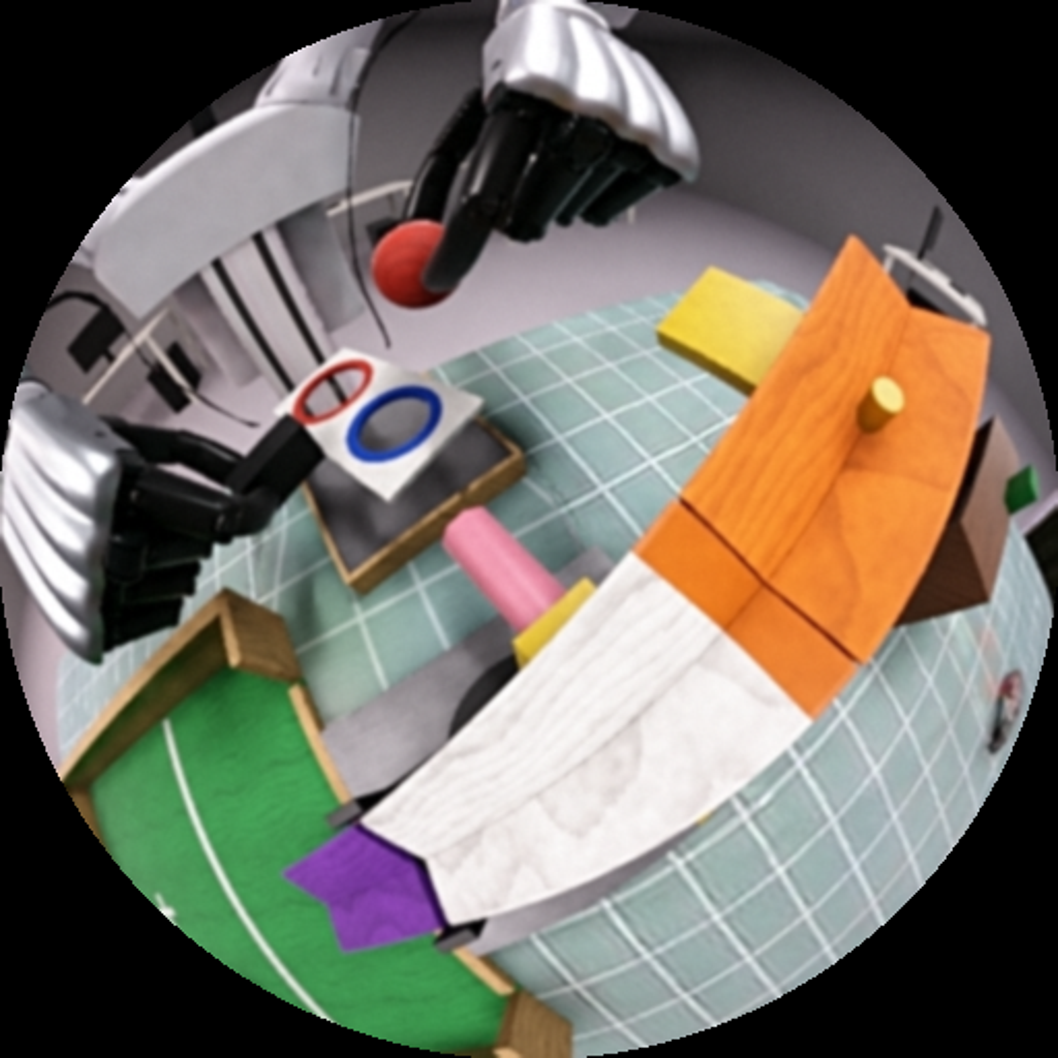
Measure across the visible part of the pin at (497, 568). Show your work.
Physical size ≈ 1.9 cm
Endpoints: (479, 587), (521, 545)
Size in the image = √((521 - 479)² + (587 - 545)²) = 59 px
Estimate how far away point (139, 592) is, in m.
0.076
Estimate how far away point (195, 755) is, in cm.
13.8
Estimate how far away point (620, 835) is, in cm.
6.3
